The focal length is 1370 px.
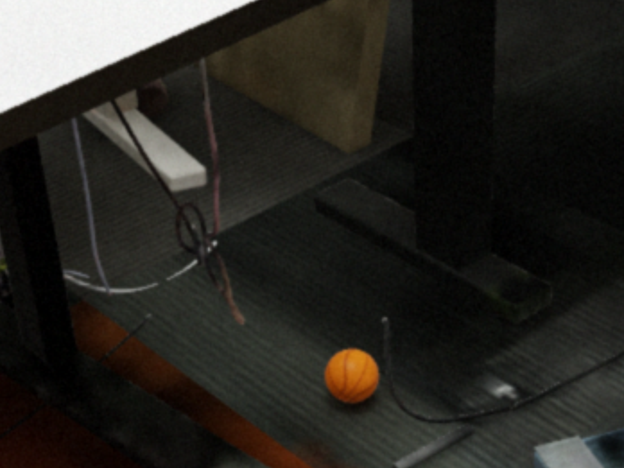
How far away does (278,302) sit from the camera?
5.777 ft

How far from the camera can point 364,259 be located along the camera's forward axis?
1835 millimetres

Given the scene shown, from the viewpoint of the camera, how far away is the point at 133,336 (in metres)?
1.71

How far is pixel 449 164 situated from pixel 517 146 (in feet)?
1.38

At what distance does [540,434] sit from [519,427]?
0.03 metres

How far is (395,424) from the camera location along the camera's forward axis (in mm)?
1553

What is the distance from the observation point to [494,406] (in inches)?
61.92

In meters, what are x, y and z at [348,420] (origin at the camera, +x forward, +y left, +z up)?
(1.562, -0.042, -0.213)

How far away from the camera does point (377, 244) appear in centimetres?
185.1

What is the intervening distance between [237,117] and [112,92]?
1299 millimetres

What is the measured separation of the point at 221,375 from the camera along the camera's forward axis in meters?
1.64

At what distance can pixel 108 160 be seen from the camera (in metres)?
2.09

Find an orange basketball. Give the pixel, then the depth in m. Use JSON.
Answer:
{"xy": [361, 372], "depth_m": 1.551}

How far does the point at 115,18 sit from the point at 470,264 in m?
0.90

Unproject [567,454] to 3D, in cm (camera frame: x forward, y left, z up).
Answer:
(137.8, -25.5, -22.0)
